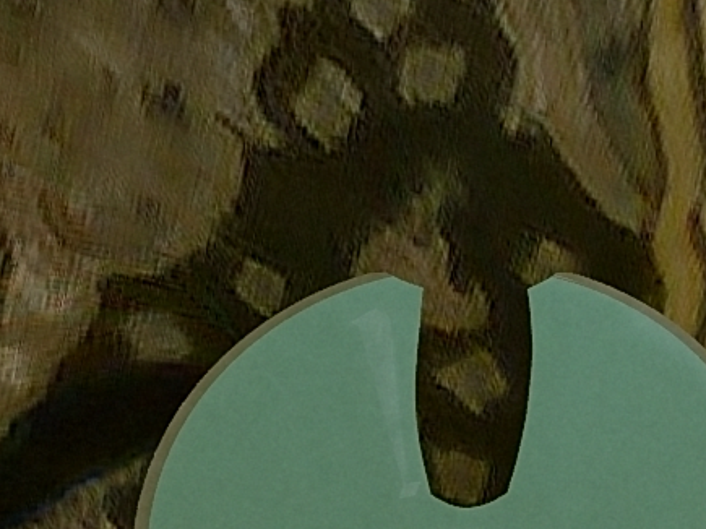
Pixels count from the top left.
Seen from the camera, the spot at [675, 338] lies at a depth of 0.137 m.
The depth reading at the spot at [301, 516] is 0.151 m.
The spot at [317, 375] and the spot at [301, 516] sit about 0.022 m from each other.
